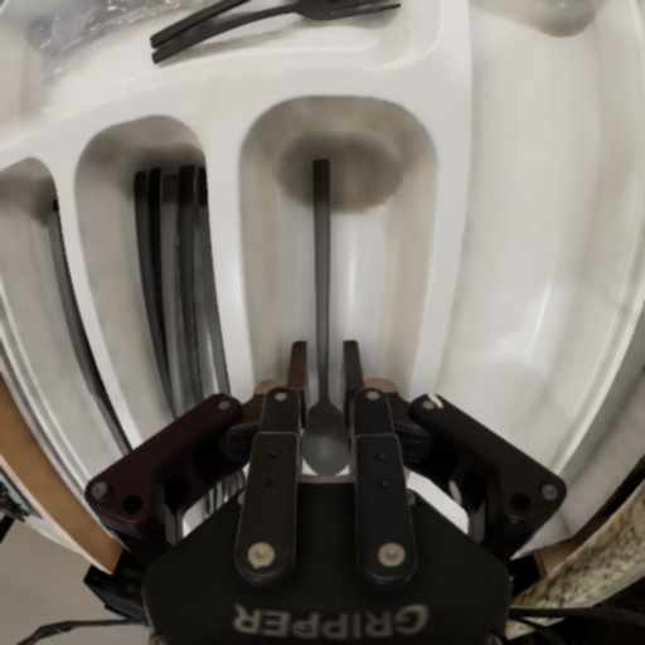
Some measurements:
Query: What depth would a depth sensor at the camera report for the small fork located at x=318, y=10? Use a full sentence.
Result: The camera sees the small fork located at x=318, y=10 at a depth of 8.1 cm.
Query: Between the knife located at x=71, y=304 and pixel x=494, y=493, which is nearer the lens? Use a full sentence.
Result: Looking at pixel x=494, y=493 and the knife located at x=71, y=304, what sits nearer the lens is pixel x=494, y=493.
Query: So how far away from us is pixel x=155, y=513 in this picture? Tell me briefly.
Result: The distance from the camera to pixel x=155, y=513 is 6.1 cm.
Query: I'm wondering how far the knife located at x=71, y=304 is from pixel x=494, y=503. Use a full sentence.
Result: The estimated distance from the knife located at x=71, y=304 to pixel x=494, y=503 is 19.7 cm.
